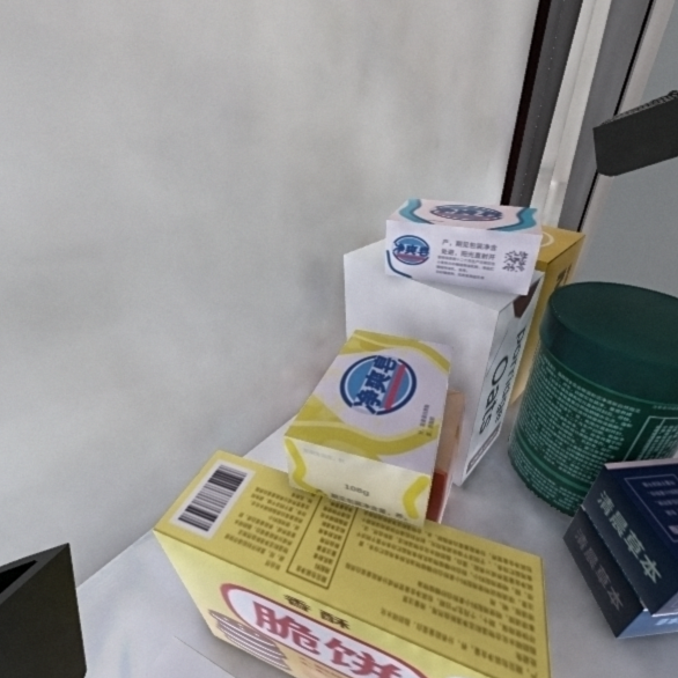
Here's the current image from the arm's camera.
Question: What distance separates the yellow biscuit box seen at <407, 638> from the camera?
Answer: I'd estimate 0.123 m.

Question: Compute the depth of the surface at <36, 661> in camera coordinates.
Answer: 0.054 m, roughly.

Question: Say how far the toothpaste box seen at <621, 618> is from the surface at <552, 408>.
Answer: I'd say 0.116 m.

Question: Figure out whether the surface at <368, 325> or the surface at <334, 373> is nearer the camera.
Answer: It's the surface at <334, 373>.

Question: Which is the more faraway one, the toothpaste box seen at <621, 618> or the surface at <502, 611>?
Answer: It's the toothpaste box seen at <621, 618>.

Question: How far does the surface at <606, 450> lie from the point of view of this shot?
Answer: It's 0.216 m away.

Question: Taking 0.1 m as the threshold, is the surface at <633, 480> beyond it from the camera?
Answer: Yes.

